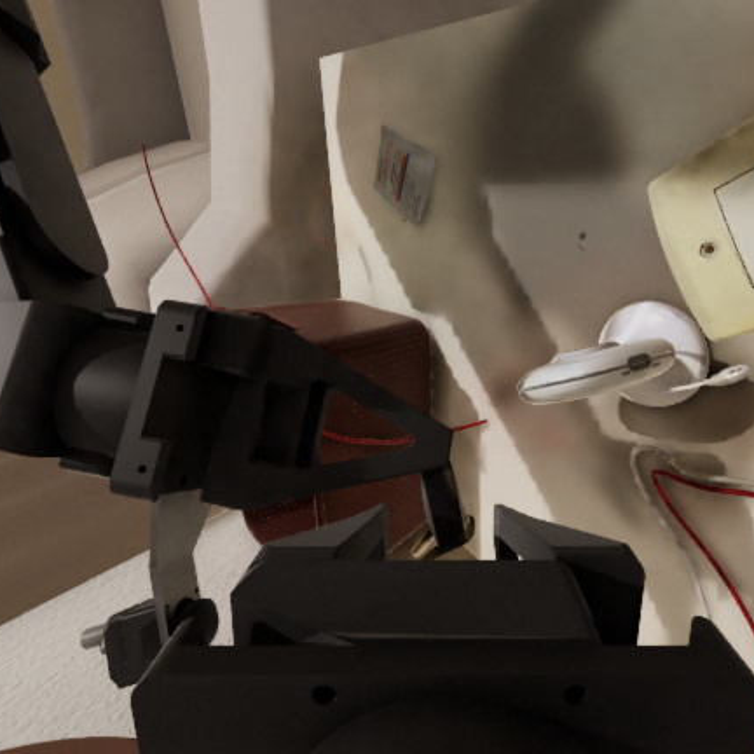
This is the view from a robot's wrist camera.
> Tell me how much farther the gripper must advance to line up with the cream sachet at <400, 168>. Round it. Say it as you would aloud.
twenty-seven centimetres
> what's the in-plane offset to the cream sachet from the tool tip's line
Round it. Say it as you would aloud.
left: three centimetres, then up: eighteen centimetres
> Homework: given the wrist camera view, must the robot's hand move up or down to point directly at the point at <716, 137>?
up
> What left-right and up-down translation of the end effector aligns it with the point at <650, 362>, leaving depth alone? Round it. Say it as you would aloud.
right: ten centimetres, then up: five centimetres
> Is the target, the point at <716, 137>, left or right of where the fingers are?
right
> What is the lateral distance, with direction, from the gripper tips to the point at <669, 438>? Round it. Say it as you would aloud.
right: fourteen centimetres
